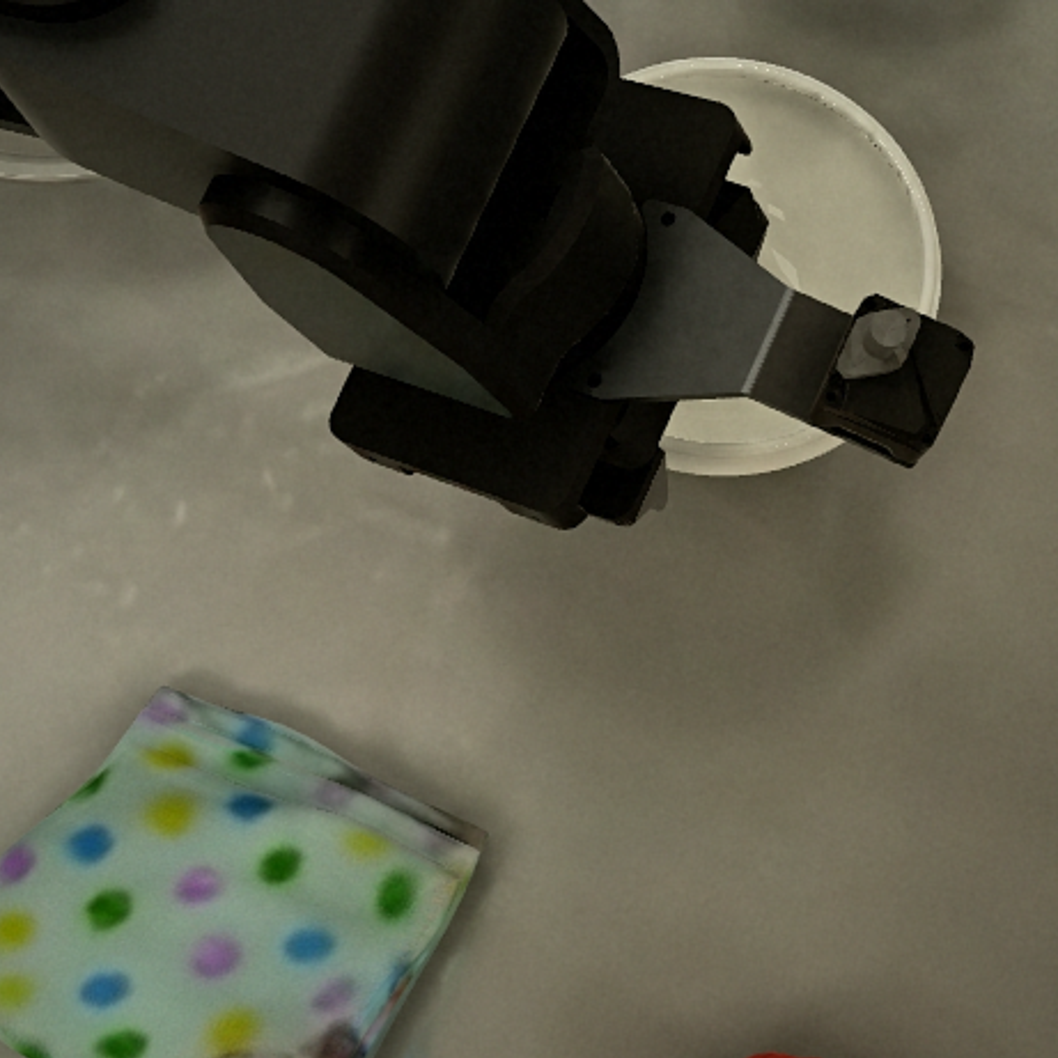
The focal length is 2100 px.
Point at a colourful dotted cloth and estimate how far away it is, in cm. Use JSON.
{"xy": [223, 916], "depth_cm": 54.3}
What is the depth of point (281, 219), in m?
0.38
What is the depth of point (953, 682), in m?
0.60
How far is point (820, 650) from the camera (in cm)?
60.0
